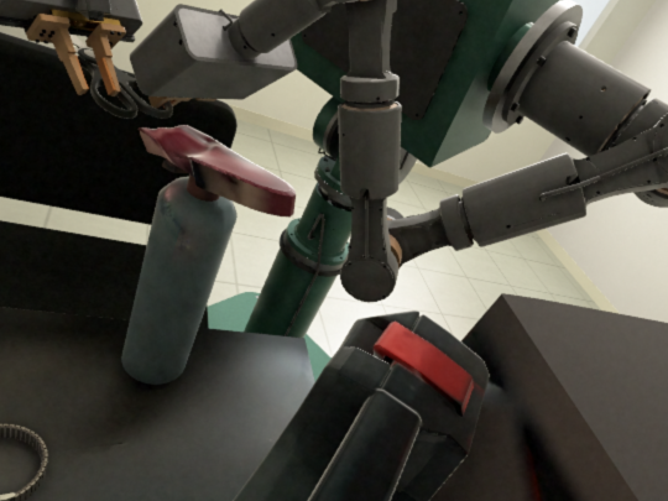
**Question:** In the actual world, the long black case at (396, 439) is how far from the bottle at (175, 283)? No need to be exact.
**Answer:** About 10 inches.

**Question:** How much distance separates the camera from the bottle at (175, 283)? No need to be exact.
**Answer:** About 16 inches.

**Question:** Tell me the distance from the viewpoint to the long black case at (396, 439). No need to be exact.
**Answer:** About 8 inches.

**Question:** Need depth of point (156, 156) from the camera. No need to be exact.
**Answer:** About 41 inches.

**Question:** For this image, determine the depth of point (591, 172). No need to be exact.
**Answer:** About 20 inches.

